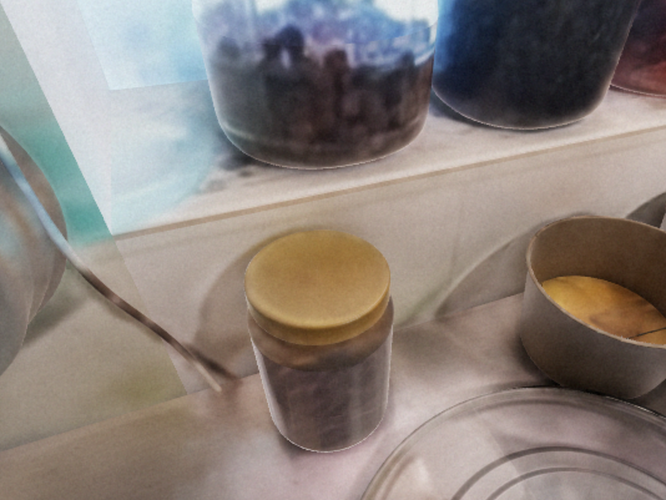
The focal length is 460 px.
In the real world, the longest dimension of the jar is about 199 mm.
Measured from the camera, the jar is 337 mm away.
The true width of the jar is 108 mm.
